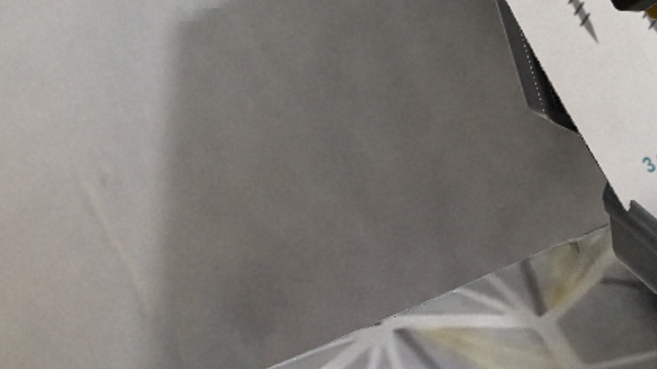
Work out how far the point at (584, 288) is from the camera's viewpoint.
~21.9 inches
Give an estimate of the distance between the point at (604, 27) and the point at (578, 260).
~3.4 inches
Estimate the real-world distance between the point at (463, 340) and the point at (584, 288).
~1.8 inches
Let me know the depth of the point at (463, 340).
~21.5 inches
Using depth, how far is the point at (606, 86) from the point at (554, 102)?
~0.9 inches
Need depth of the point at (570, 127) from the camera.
~21.6 inches
